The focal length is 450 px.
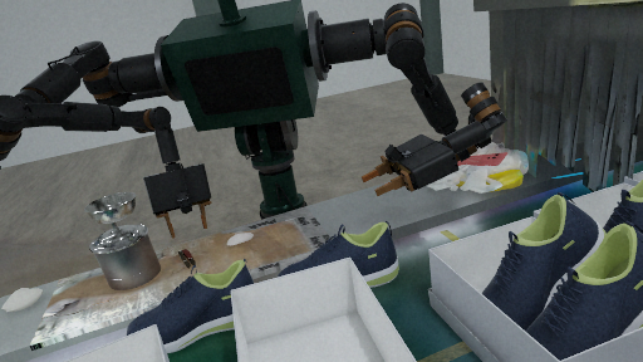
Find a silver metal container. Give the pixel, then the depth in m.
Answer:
[122, 262], 0.998 m

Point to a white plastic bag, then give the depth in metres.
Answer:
(521, 159), 1.209 metres

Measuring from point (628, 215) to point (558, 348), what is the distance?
0.30 meters

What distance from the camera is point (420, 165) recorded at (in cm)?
84.4

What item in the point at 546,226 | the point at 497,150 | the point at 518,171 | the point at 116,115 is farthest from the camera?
the point at 497,150

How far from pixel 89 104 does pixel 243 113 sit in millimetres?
347

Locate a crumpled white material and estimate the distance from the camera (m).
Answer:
[485, 189], 1.180 m

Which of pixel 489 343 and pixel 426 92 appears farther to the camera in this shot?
pixel 426 92

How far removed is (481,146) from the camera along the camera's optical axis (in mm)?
1207

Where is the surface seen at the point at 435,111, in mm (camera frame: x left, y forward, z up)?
(-278, 1104, 171)

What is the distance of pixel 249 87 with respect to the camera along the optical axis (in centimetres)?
109.1

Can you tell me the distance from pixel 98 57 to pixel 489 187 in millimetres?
1056

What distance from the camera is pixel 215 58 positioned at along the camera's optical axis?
1050 mm

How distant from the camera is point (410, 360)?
1.926ft

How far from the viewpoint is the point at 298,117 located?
44.89 inches

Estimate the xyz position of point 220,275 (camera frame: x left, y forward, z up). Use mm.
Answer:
(203, 904, -190)

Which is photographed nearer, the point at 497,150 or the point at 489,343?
the point at 489,343

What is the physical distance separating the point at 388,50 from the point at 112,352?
2.604 ft

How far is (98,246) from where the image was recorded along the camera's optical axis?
100.4cm

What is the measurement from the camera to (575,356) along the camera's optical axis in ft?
1.76
